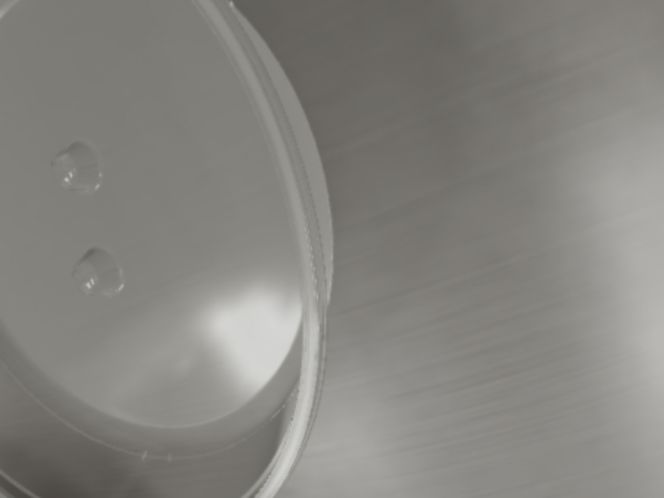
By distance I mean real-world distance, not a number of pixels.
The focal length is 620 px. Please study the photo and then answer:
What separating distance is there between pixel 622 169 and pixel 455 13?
74 mm

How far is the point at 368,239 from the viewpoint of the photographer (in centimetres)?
21.6

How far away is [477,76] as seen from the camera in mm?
187

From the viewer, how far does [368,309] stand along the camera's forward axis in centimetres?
22.4

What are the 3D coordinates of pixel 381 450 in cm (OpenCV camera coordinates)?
(1.9, 8.2, 24.2)

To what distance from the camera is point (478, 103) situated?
0.620 ft

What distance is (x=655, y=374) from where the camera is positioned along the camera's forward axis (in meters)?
0.195

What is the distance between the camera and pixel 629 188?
7.10 inches

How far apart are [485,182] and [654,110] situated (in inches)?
2.36

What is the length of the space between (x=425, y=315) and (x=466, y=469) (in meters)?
0.069

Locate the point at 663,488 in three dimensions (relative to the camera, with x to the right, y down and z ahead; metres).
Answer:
(0.126, 0.099, 0.207)

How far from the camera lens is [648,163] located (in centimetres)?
17.6

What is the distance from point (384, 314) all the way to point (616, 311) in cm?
8.2

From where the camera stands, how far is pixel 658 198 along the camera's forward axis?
0.584 feet

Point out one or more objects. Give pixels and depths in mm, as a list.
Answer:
- clear container [117, 359]: 273 mm
